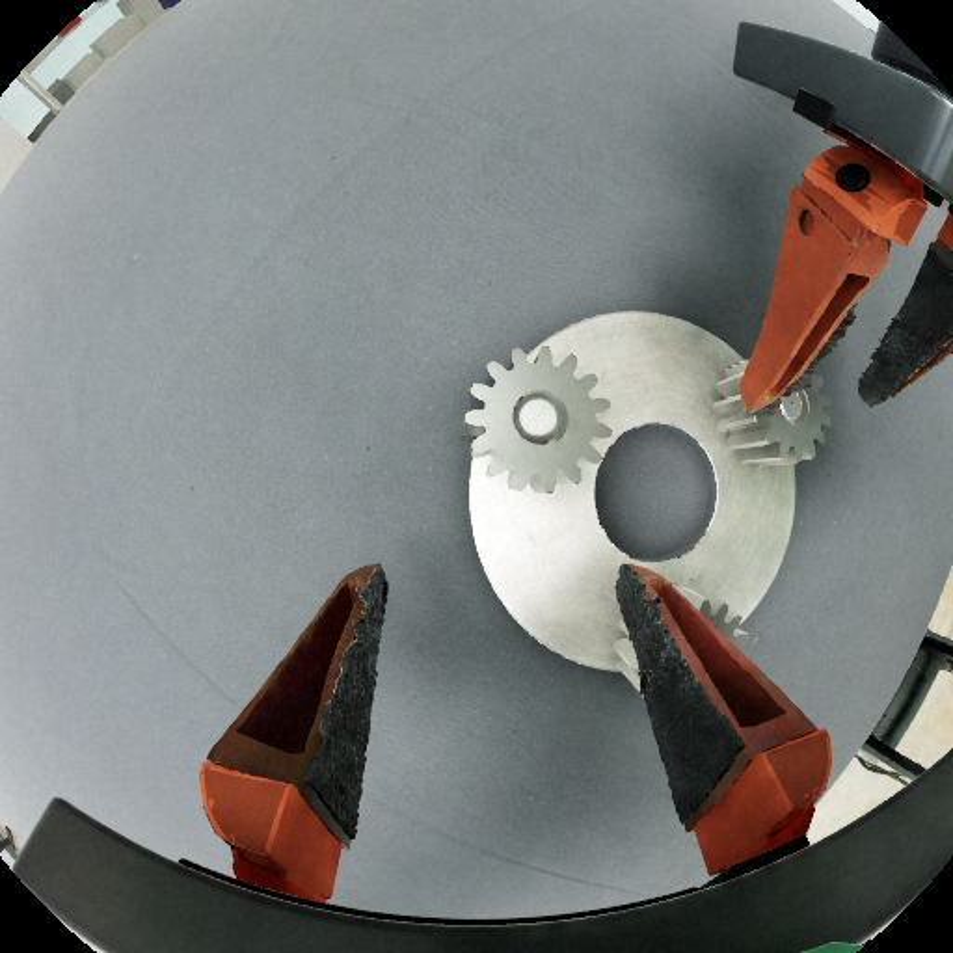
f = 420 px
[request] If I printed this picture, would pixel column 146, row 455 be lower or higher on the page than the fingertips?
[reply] Pixel column 146, row 455 is higher in the picture.
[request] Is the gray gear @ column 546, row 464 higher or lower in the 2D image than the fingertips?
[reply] The gray gear @ column 546, row 464 is higher in the 2D image.
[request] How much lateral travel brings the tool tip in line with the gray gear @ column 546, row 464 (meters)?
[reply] Looks like 0.012 m to the right.
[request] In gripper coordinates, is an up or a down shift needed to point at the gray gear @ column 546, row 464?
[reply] Shift up.
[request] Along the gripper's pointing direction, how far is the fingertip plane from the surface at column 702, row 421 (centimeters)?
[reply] 5.5 cm ahead.
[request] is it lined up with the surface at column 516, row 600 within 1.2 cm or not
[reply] no
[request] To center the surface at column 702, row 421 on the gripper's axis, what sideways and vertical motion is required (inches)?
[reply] Move the gripper 3.1 in to the right and 1.2 in up.
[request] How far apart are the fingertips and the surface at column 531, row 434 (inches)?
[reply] The surface at column 531, row 434 is 1.7 in away.
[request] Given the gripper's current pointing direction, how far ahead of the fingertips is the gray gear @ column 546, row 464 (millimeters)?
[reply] Around 23 mm to go.
